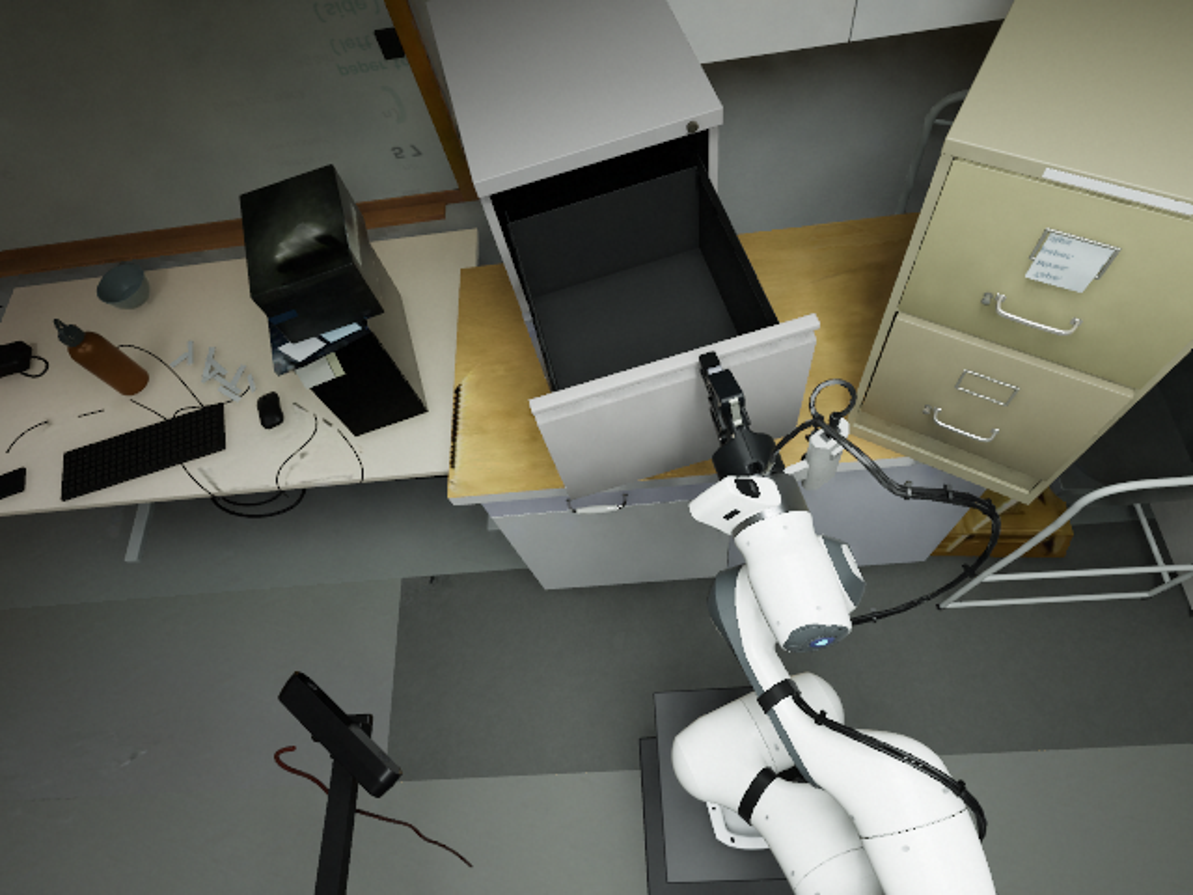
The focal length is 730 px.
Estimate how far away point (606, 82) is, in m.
1.119
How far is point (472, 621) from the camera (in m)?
2.423
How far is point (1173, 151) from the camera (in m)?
0.815
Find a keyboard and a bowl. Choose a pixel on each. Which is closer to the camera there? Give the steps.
Keyboard: at (122, 463), depth ≈ 196.7 cm
Bowl: at (129, 297), depth ≈ 216.8 cm
Depths: 196.7 < 216.8
Answer: keyboard
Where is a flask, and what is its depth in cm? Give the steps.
Pixel: (120, 377)
Opposite edges: (54, 324), (143, 387)
Size in pixels = √((143 − 54)² + (387 − 324)²) = 109 px
Physical size ≈ 28.0 cm
Depth = focal length × physical size ÷ size in pixels = 730 × 28.0 ÷ 109 = 187.5 cm
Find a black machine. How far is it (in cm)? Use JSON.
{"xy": [325, 271], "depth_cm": 142.4}
